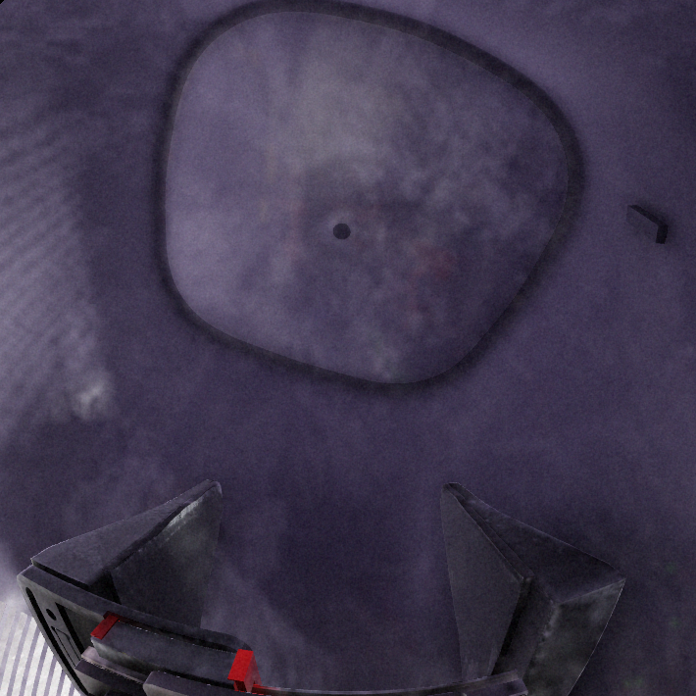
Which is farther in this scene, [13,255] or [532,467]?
[532,467]

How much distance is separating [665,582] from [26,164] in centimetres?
22.7

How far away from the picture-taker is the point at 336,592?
0.137m

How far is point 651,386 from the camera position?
0.079m

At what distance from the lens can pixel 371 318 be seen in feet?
0.616

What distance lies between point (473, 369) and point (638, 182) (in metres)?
0.139

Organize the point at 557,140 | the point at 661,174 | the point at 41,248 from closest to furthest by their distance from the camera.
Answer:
the point at 661,174, the point at 41,248, the point at 557,140

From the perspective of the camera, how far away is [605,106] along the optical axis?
0.216 feet

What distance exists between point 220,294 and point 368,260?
0.090m

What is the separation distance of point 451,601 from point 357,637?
0.048 m

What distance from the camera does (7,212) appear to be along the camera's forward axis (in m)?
0.064

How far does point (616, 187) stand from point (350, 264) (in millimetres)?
126

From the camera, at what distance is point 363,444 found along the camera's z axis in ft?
0.646

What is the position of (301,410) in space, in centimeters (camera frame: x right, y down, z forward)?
(-2.8, 3.7, 20.3)

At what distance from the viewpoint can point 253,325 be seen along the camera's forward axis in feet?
0.669

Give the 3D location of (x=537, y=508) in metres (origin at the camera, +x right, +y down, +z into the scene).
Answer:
(0.076, 0.064, 0.113)

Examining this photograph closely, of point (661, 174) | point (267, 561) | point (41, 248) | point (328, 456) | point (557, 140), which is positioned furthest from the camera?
point (328, 456)

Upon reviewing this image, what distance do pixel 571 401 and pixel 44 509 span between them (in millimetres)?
229

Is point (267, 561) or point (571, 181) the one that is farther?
point (267, 561)

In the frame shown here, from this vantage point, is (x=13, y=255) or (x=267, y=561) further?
(x=267, y=561)

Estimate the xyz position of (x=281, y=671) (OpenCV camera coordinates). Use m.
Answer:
(-0.031, 0.147, 0.104)

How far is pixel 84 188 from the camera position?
0.318ft

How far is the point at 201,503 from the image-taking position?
0.340ft
